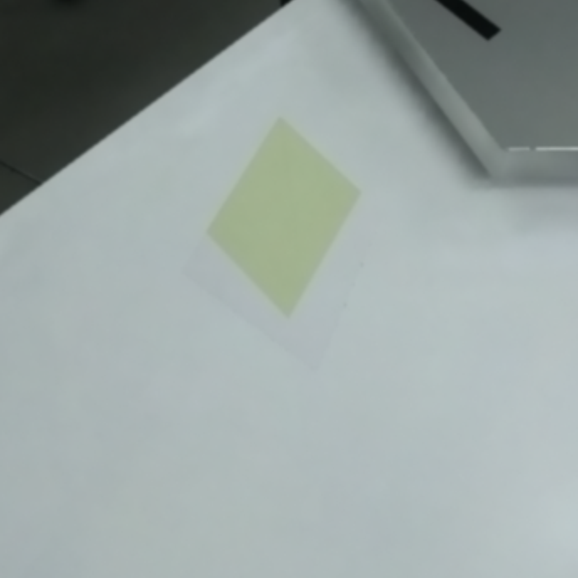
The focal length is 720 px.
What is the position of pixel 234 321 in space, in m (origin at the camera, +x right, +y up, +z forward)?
(-0.023, -0.014, 0.305)

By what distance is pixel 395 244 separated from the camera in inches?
12.35

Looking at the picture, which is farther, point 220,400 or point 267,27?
point 267,27

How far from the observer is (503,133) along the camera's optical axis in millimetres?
306

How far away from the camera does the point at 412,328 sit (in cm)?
29.8

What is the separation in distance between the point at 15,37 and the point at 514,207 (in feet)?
4.160

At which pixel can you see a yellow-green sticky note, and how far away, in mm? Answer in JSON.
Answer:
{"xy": [296, 291], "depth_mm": 308}

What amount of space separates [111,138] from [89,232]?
50mm

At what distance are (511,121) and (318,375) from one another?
134 mm

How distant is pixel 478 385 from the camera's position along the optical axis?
0.287 metres

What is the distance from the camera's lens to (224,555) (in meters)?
0.269

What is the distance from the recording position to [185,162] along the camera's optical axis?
1.108ft

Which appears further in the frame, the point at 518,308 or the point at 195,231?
the point at 195,231

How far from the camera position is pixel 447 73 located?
320 millimetres

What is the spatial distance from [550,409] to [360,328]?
0.266ft

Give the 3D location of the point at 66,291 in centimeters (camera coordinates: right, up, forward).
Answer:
(-9.8, -0.1, 31.7)

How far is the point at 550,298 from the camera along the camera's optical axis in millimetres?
299

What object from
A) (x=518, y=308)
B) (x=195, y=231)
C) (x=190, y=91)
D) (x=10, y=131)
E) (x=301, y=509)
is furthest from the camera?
(x=10, y=131)
